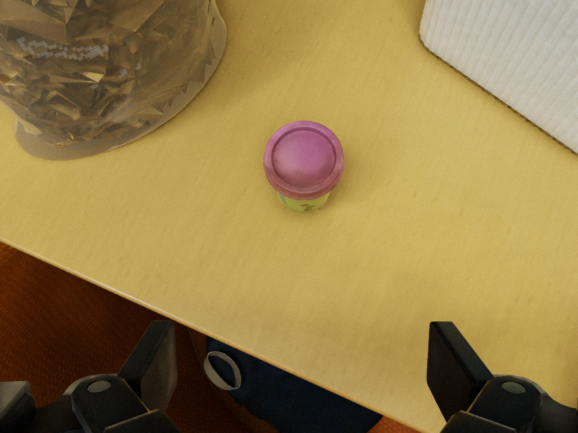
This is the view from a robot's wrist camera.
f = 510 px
Query: How far back from the lens is the band at 214,376? Tell me briefly.
Result: Around 57 cm.
Query: How far back from the lens is pixel 534,35? Tell me briefly.
Result: Around 30 cm.
Query: How far back from the lens is pixel 294,354? Tell me briefly.
Result: Around 32 cm.
